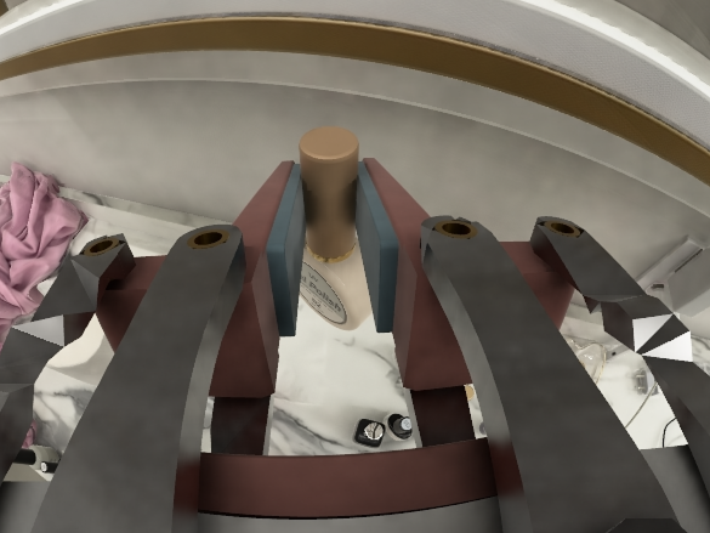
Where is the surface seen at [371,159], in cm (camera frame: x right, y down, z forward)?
(0.5, -3.3, 10.5)

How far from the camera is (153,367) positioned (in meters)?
0.02

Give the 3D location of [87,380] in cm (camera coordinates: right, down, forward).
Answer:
(-33.7, 14.5, 33.6)

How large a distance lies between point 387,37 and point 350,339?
36.7cm

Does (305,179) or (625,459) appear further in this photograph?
(305,179)

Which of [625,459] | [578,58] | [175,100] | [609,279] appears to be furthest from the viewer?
[175,100]

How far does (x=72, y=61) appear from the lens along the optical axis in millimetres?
119

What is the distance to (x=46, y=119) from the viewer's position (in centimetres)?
31.2

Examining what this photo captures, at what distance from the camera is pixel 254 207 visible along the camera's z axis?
0.07 m

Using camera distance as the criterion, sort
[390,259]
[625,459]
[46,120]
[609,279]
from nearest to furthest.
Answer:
[625,459]
[609,279]
[390,259]
[46,120]

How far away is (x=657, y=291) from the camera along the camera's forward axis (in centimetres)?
30.0

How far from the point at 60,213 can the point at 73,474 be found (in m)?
0.64

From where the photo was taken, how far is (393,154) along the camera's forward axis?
278 mm

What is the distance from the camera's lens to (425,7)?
3.37 inches

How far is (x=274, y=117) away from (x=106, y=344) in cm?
29.2

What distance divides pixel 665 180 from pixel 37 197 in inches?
31.85

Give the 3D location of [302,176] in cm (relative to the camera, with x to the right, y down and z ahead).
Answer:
(-1.4, -2.4, 9.1)

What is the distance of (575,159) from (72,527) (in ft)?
0.99

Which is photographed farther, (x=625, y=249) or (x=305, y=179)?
(x=625, y=249)

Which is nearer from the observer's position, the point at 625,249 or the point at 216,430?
the point at 216,430

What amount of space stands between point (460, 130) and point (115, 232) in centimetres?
54.0

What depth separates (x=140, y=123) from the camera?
0.988 feet

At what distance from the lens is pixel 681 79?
0.07m
